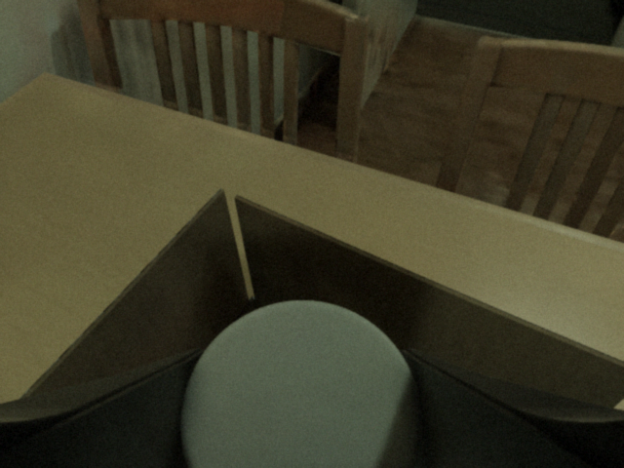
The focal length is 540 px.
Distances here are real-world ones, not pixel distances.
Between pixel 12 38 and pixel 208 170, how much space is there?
424mm

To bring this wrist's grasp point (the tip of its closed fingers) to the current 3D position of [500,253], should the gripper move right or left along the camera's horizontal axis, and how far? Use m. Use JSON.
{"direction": "right", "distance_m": 0.216}

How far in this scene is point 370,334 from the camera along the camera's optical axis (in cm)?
10.6

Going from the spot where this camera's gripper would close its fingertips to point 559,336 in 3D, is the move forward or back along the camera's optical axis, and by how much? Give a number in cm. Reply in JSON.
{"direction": "forward", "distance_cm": 9.2}

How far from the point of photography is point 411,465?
0.308ft

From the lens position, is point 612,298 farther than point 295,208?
No

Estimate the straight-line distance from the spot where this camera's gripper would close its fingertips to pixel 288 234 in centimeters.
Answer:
14.6

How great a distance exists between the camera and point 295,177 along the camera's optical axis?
0.70 meters

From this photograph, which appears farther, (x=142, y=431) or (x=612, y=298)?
(x=612, y=298)

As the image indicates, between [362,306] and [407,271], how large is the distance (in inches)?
1.86

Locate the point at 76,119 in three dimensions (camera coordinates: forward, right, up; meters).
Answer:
(0.777, -0.336, 0.164)

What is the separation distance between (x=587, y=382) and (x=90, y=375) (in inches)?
8.15

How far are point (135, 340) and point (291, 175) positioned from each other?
0.47m

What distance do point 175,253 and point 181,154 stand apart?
49.8 centimetres

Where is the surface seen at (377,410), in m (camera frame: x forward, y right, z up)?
(0.099, 0.012, -0.032)

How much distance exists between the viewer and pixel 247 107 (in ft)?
3.11

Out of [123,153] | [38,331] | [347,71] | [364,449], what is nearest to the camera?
[364,449]

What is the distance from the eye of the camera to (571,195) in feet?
5.75

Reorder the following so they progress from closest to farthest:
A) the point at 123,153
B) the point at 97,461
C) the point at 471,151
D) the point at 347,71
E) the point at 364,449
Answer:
the point at 97,461, the point at 364,449, the point at 123,153, the point at 347,71, the point at 471,151

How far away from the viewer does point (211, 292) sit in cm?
29.8

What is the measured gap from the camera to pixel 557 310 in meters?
0.56

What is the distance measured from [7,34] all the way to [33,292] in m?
0.48

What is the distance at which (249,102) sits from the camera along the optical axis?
943mm

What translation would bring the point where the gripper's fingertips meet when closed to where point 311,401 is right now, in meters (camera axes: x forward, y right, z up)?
(-0.024, 0.003, -0.001)

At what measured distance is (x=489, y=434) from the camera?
65mm

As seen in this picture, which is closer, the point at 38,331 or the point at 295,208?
the point at 38,331

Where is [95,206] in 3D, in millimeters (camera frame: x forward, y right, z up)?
(664, -265, 34)
